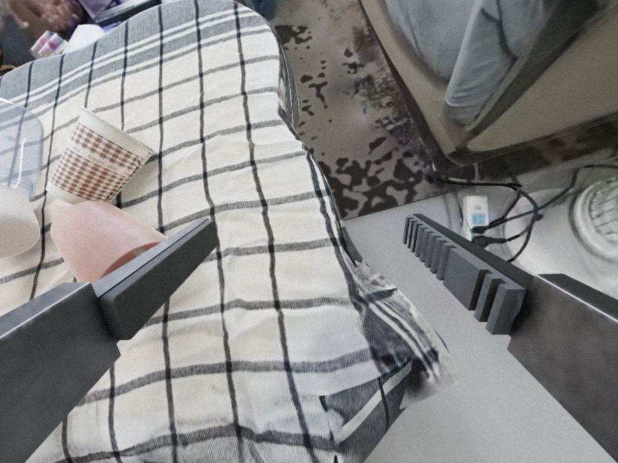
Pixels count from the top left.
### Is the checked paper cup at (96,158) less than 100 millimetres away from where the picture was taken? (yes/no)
No.

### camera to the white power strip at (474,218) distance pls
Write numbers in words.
Six hundred twenty-four millimetres.

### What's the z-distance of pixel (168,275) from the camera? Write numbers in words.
Sixty-five millimetres.

